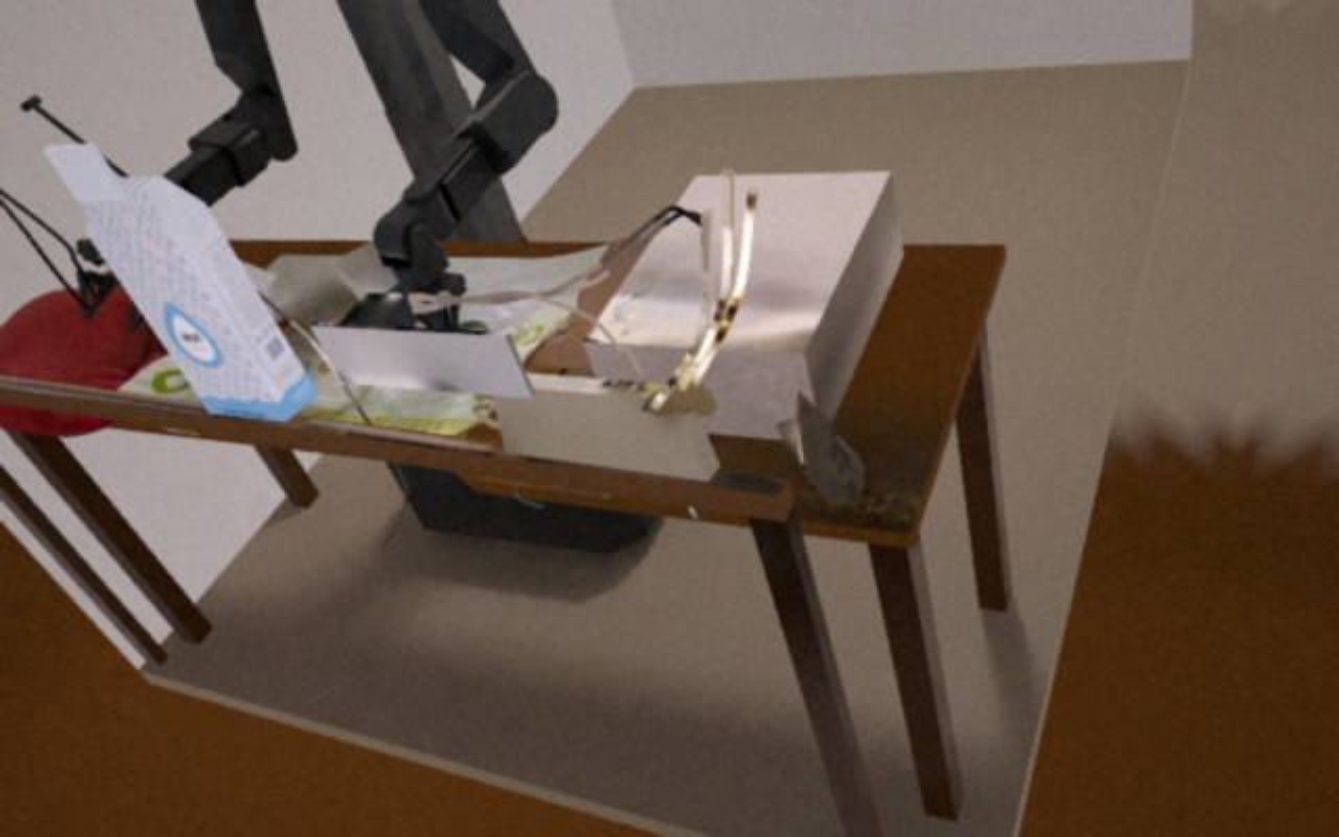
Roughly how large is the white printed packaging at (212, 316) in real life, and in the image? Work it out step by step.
Actual size ~ 41.5 cm
Edges: (93, 142), (285, 422)
Size in pixels = sqrt((285 - 93)**2 + (422 - 142)**2) = 340 px
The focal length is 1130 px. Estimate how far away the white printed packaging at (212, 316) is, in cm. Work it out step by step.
Depth = focal length * actual size / size in pixels = 1130 * 41.5 / 340 = 137.9 cm
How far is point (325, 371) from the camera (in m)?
1.813
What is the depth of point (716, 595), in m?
2.246
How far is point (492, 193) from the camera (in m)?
2.194
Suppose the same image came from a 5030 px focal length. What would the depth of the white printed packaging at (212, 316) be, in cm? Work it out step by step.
Depth = focal length * actual size / size in pixels = 5030 * 41.5 / 340 = 614.0 cm
